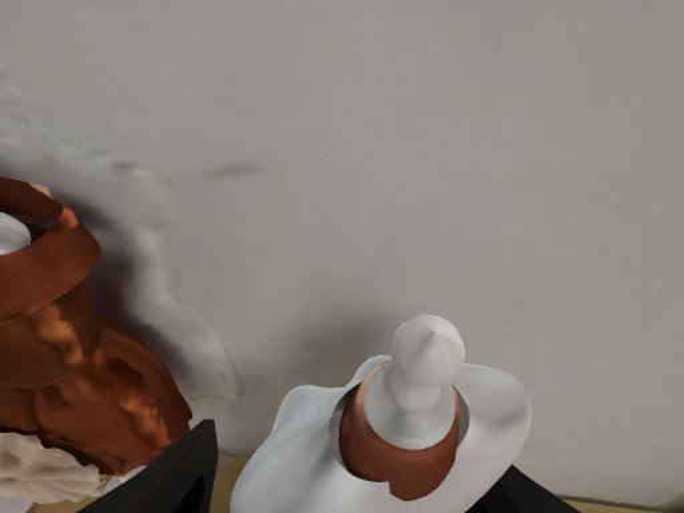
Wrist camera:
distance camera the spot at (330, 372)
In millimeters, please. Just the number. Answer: 230
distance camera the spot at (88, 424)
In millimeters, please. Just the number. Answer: 179
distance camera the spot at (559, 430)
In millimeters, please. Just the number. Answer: 244
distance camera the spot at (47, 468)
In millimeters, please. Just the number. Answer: 191
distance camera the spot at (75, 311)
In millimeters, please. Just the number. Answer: 152
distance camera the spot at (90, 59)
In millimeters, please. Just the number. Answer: 126
